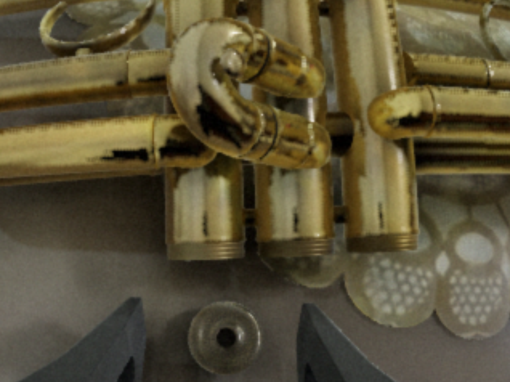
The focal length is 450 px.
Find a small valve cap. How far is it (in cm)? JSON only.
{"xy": [215, 321], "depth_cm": 12.3}
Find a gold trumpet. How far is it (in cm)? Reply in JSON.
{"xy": [438, 95], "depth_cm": 10.0}
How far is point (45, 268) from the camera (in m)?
0.130
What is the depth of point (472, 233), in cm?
14.9
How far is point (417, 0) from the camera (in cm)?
14.8
